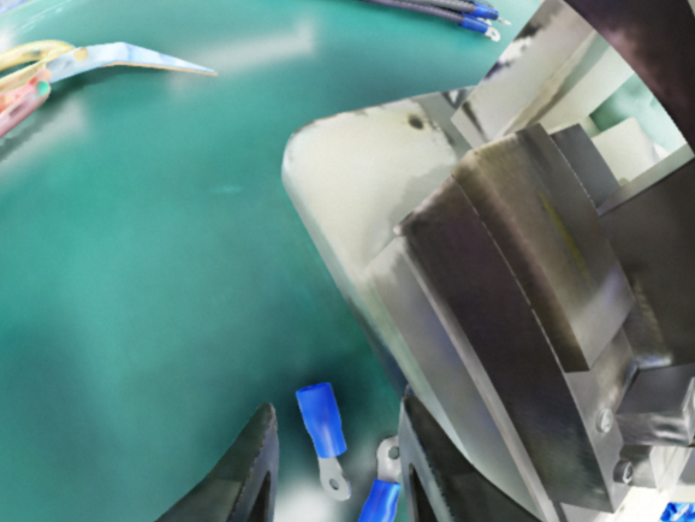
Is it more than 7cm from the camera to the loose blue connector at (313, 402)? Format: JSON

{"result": true}

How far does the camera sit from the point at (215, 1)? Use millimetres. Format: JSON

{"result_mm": 175}

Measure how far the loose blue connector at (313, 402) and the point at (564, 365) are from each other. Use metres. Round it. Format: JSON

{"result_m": 0.08}

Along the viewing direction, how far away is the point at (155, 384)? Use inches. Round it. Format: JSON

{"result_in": 4}

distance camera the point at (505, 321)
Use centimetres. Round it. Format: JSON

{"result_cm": 8}

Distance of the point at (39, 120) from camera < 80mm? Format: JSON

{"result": false}

